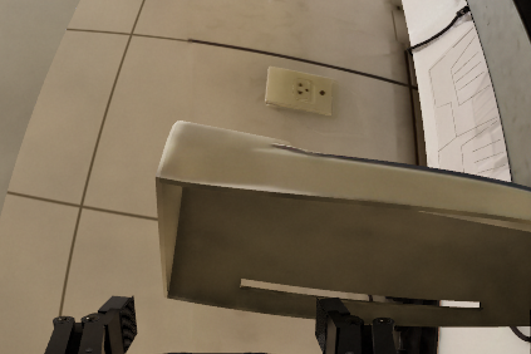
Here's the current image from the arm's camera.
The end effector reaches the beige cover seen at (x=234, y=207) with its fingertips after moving 0.2 cm to the right, 2.6 cm up and 12.9 cm forward.
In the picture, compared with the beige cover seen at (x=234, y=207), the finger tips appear lower.
